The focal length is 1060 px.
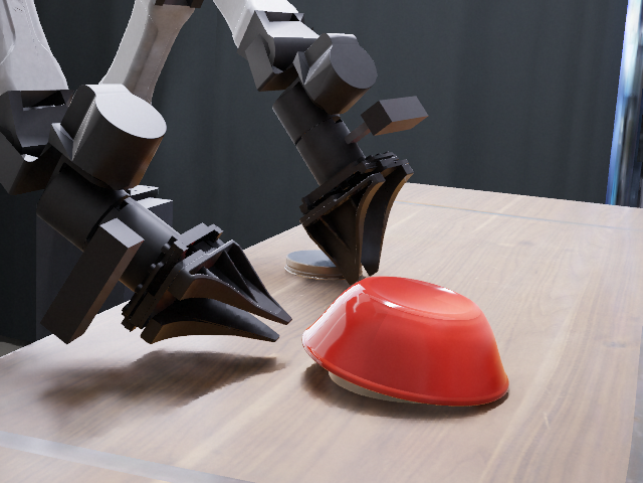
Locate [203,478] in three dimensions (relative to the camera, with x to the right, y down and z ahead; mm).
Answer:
(-70, 140, 629)

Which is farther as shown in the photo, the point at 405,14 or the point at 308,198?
the point at 405,14

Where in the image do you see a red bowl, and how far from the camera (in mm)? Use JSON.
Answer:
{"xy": [427, 332], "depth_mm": 762}

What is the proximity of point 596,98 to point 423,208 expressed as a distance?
135.4 cm

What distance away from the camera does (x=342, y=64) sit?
3.451 ft

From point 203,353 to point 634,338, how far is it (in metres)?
0.401

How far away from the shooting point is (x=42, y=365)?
80.9 centimetres

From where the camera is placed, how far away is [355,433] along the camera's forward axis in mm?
713

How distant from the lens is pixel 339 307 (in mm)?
802

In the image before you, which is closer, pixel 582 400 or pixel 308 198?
pixel 582 400

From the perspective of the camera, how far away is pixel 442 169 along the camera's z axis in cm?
294.4

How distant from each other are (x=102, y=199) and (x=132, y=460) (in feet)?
0.767

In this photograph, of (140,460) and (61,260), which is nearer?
(140,460)

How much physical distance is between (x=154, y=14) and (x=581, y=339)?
2.228 feet

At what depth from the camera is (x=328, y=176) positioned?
3.600 ft

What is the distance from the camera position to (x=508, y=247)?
135.8 centimetres

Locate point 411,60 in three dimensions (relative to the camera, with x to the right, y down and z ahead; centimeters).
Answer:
(25.0, -50.2, 295.2)

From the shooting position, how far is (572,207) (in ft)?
5.564
